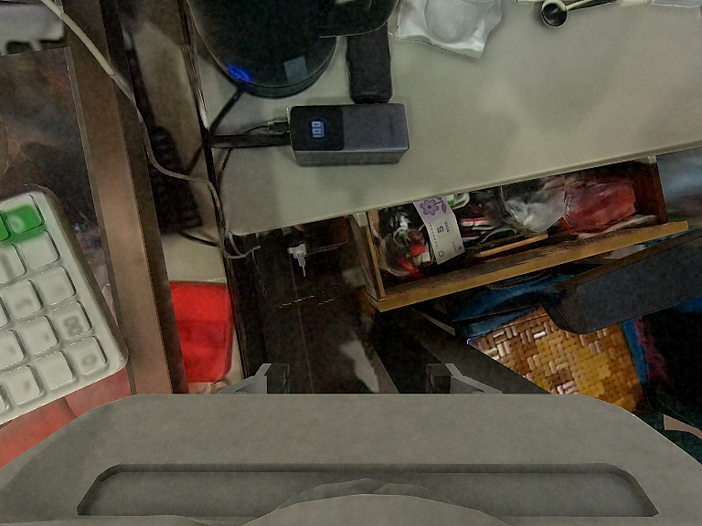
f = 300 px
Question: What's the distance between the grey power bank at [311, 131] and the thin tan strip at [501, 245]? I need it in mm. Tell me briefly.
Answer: It comes to 355 millimetres.

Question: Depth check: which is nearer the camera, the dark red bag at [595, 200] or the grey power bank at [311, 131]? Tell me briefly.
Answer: I'd say the grey power bank.

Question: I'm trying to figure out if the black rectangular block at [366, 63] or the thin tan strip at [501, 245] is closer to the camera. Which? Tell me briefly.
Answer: The black rectangular block.

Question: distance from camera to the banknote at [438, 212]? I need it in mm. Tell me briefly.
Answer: That's 524 millimetres.

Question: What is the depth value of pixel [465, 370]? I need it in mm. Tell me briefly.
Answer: Depth: 492 millimetres.

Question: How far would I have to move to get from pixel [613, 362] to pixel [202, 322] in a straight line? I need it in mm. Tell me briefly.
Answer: They're about 917 millimetres apart.

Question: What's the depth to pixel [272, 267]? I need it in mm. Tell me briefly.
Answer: That's 683 millimetres.

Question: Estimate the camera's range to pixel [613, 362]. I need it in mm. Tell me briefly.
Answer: It's about 735 millimetres away.

